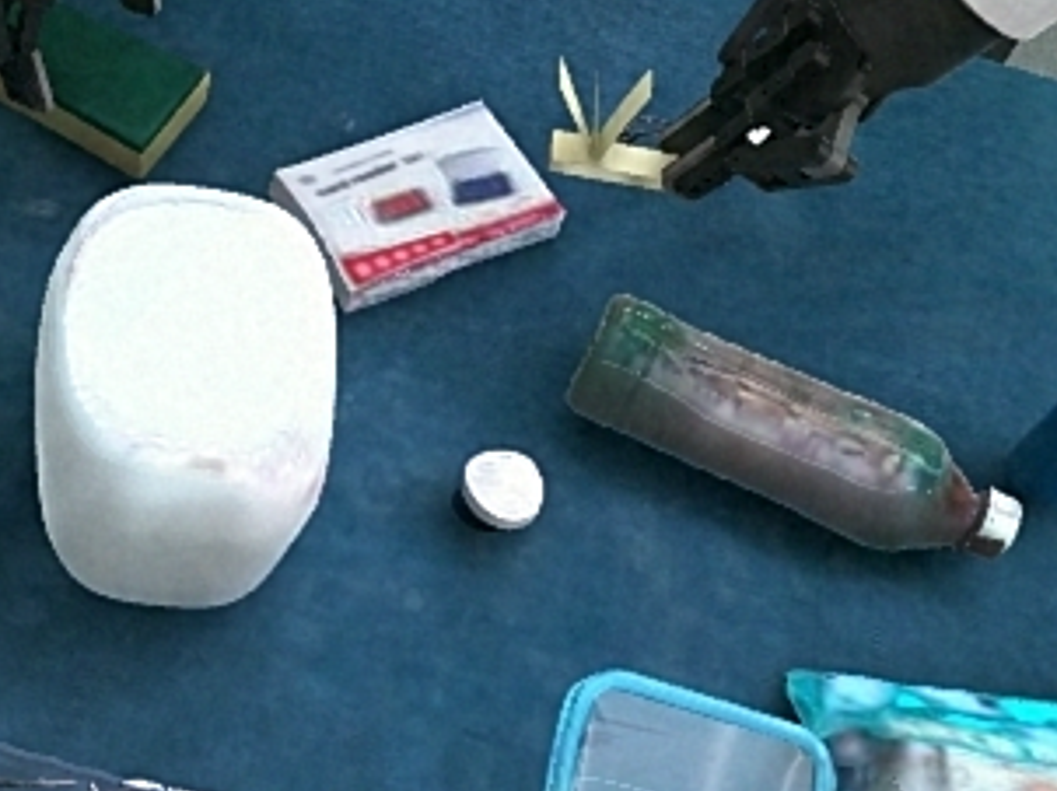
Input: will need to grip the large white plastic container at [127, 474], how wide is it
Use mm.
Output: 115 mm
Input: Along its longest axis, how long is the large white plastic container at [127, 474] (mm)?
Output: 174 mm
